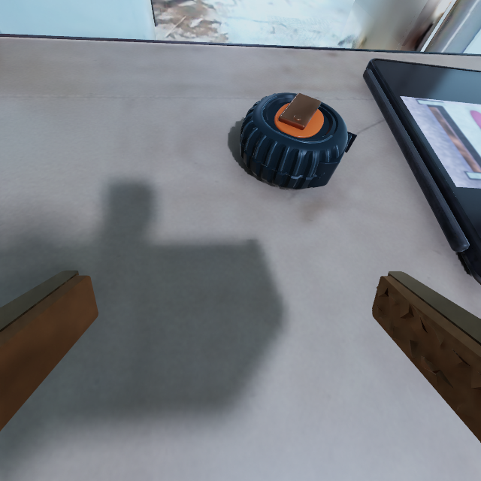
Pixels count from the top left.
[request] How far is the surface at column 39, row 58 from the end of the gripper fingers? Answer in a sentence.
[reply] The gap from the gripper tips to the surface at column 39, row 58 is around 31.2 cm.
[request] What forward distance along the approach axis separates the fingertips from the surface at column 367, row 234? Answer in a sentence.
[reply] Along the tool axis, the surface at column 367, row 234 sits beyond the tool tip by 9.6 cm.
[request] Which vertical adjustment, up or down in the camera picture, aims the jaws straight at the surface at column 233, row 457? Answer in a sentence.
[reply] In the wrist camera image, pointing straight at the surface at column 233, row 457 requires the gripper to move down.
[request] Please estimate how far the surface at column 233, row 457 lies ahead of the gripper tips along its pointing axis. Answer in a sentence.
[reply] For the fingertips to be even with the surface at column 233, row 457, the arm must advance 0.8 cm.
[request] left or right of the jaws: the surface at column 367, row 234
Answer in a sentence.
[reply] Horizontally, the surface at column 367, row 234 is offset from the gripper to the right.
